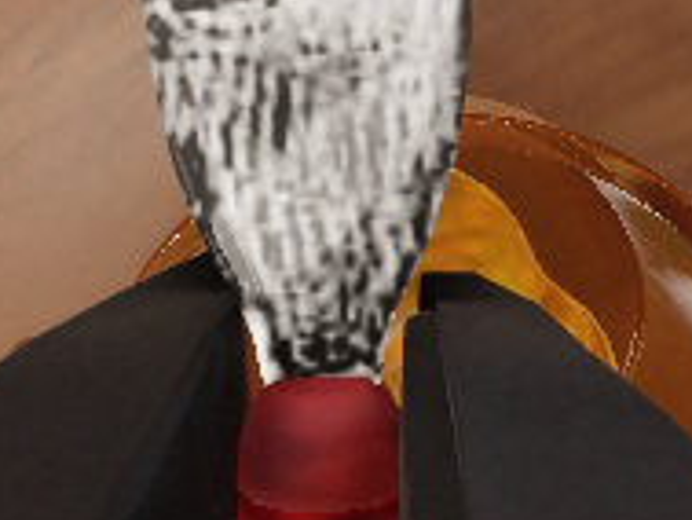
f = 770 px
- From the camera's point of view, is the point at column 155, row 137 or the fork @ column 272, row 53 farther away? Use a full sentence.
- Of the fork @ column 272, row 53 and the point at column 155, row 137, the one sitting further away is the point at column 155, row 137.
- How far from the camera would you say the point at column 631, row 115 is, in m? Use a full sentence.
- The point at column 631, row 115 lies at roughly 0.121 m from the camera.
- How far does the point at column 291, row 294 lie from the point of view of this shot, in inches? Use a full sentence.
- The camera sees the point at column 291, row 294 at a depth of 2.4 in.
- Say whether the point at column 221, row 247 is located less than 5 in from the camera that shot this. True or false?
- True
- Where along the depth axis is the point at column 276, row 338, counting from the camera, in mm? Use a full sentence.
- The point at column 276, row 338 has a depth from the camera of 61 mm.
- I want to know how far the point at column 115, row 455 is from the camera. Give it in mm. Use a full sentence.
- In camera coordinates, the point at column 115, row 455 has a depth of 41 mm.
